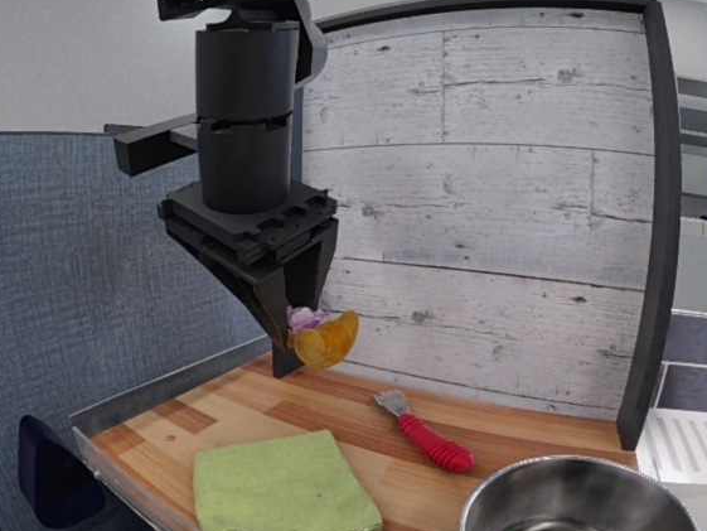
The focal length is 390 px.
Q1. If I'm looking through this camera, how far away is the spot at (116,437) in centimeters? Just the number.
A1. 25.3

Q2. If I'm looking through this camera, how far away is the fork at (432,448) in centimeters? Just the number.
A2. 24.7

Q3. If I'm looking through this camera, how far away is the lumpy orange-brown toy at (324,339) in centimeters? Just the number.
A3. 26.2

